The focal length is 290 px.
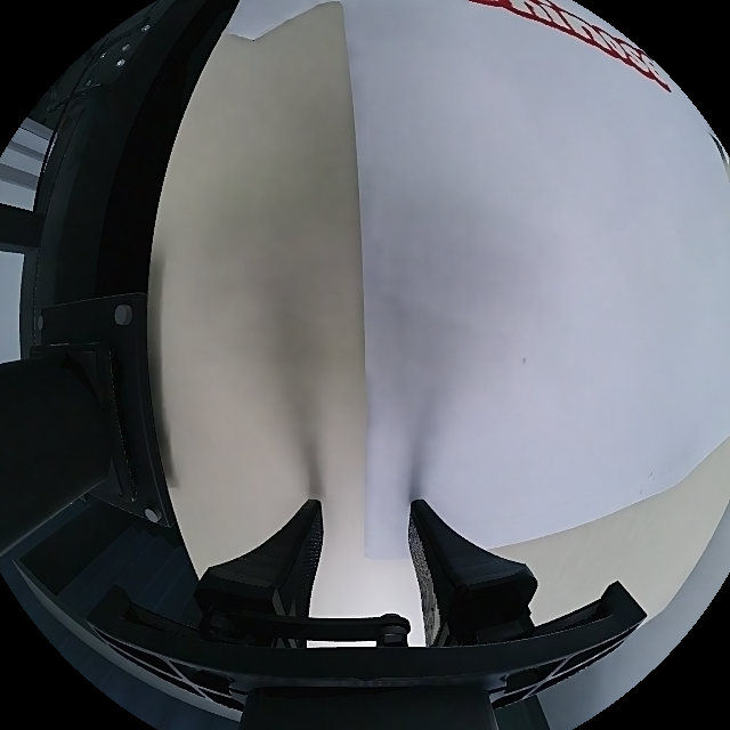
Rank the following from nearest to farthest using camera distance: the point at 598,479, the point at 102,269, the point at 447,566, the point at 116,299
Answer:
the point at 447,566 → the point at 116,299 → the point at 598,479 → the point at 102,269

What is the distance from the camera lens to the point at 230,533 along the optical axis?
136 millimetres

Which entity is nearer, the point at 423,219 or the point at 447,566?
the point at 447,566

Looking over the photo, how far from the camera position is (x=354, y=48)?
0.313ft

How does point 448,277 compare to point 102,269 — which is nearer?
point 448,277

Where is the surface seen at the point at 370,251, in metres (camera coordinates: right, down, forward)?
(0.002, -0.047, 0.114)

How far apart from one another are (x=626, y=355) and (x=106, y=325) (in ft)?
0.903

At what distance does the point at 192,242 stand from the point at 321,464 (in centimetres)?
12.5

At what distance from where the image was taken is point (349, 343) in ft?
0.397

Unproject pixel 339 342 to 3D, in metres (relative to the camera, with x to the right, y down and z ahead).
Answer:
(-0.011, -0.009, 0.121)

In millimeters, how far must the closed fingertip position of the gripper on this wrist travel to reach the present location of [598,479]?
143

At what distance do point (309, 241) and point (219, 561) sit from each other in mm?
196

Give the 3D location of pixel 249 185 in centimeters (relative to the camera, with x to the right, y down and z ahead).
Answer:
(-5.5, -8.5, 11.1)

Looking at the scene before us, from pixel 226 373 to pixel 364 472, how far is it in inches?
3.11

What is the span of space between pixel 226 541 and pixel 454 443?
143mm

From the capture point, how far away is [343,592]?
0.464 ft

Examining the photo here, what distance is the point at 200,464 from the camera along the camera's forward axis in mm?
130

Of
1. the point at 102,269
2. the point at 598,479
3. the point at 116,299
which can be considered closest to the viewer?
the point at 116,299

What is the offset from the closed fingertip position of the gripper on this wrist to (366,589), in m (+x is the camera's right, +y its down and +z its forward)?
(0.001, 0.066, 0.019)

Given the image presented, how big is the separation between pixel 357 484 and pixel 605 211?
0.200 metres

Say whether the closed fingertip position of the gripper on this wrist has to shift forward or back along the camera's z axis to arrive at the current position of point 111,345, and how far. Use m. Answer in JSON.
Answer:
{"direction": "back", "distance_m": 0.019}

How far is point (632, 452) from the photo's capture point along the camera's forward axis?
0.124 metres

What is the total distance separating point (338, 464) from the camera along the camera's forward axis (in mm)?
128

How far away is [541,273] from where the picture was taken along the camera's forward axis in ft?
0.370

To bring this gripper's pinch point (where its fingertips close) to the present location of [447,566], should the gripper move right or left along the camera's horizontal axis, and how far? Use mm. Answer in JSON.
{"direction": "right", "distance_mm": 23}

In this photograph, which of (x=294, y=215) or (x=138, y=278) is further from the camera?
(x=138, y=278)

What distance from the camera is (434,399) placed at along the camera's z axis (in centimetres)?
12.2
